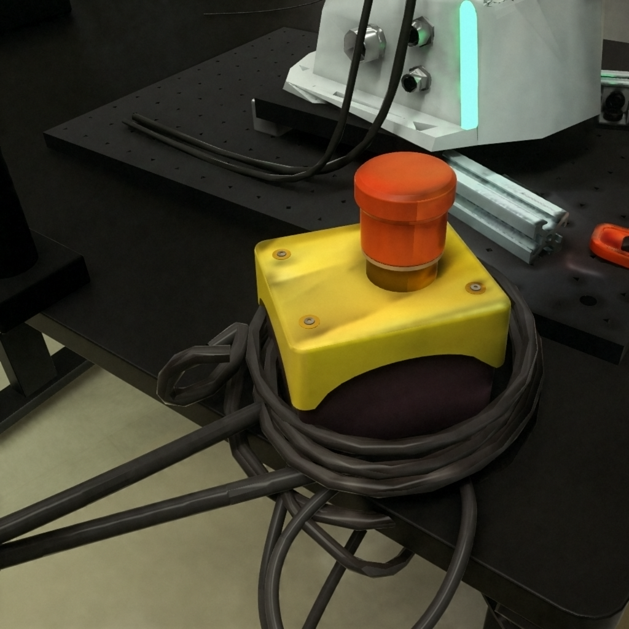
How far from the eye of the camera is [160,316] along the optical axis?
1.264ft

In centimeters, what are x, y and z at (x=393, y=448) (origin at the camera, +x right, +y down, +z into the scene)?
(3.1, 5.3, 27.8)

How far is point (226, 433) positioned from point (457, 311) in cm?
10.9

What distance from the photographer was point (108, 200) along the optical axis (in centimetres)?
49.0

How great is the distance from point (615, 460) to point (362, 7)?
1.039 ft

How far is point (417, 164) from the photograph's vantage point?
27.1 cm

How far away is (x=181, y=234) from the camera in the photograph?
17.72 inches

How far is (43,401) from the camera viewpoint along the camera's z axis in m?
1.43

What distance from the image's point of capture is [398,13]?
429 mm

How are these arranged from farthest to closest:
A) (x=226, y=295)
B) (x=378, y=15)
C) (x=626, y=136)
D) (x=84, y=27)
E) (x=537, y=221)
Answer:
(x=84, y=27) → (x=626, y=136) → (x=378, y=15) → (x=226, y=295) → (x=537, y=221)

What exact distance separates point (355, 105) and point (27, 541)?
1.090 feet

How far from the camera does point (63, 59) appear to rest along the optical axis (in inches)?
28.67

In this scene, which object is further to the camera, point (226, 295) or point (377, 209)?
point (226, 295)

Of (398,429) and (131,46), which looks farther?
(131,46)

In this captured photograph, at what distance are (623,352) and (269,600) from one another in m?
0.20

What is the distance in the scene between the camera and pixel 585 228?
16.23 inches

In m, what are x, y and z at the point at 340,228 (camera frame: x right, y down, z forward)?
(0.012, -0.040, 0.325)

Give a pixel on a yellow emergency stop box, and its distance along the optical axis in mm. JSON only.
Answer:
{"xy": [336, 303], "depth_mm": 281}
